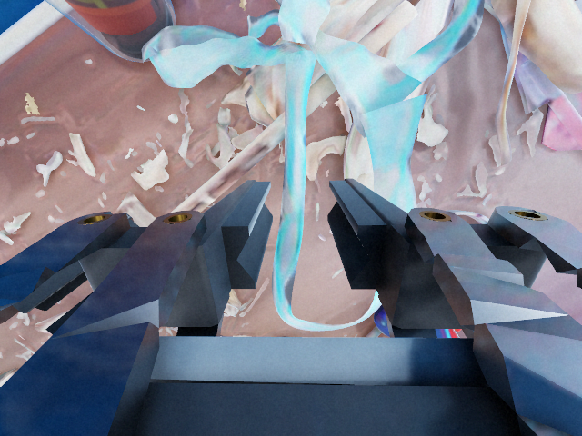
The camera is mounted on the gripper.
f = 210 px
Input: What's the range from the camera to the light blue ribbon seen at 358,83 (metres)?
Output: around 0.104 m
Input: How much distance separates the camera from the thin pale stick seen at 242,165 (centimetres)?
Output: around 12.1 cm
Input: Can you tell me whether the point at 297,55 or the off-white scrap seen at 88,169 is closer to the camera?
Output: the point at 297,55
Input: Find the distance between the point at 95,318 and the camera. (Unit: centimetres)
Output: around 2.3 cm
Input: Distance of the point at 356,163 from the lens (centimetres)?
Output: around 17.1 cm
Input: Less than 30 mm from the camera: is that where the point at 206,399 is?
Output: yes
